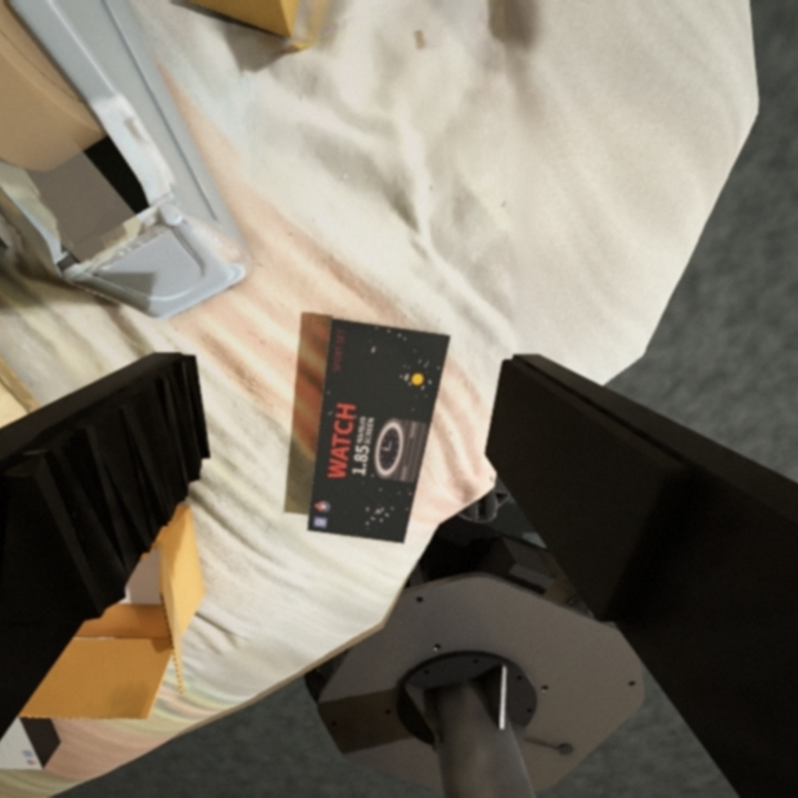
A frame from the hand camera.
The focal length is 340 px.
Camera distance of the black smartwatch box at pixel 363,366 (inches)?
~10.7 in
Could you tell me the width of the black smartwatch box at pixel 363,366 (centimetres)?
~9.4 cm
